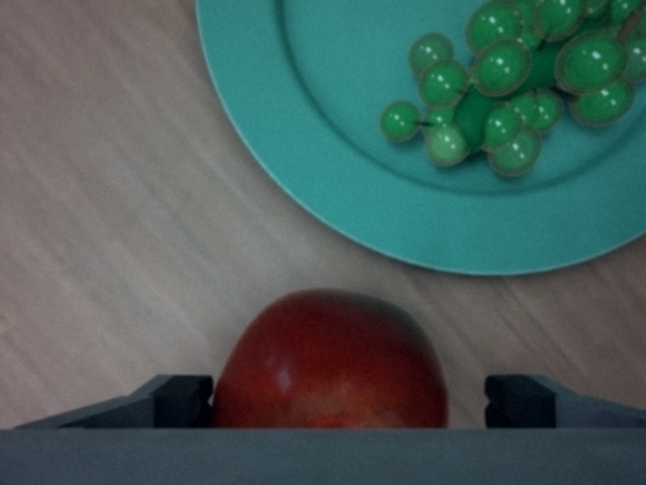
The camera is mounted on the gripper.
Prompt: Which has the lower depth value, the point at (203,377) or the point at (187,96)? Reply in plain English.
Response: The closer one is the point at (203,377).

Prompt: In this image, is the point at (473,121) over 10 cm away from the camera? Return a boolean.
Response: True

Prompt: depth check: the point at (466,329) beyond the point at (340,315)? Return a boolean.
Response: True

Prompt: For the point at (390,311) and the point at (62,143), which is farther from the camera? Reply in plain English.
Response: Farther: the point at (62,143)

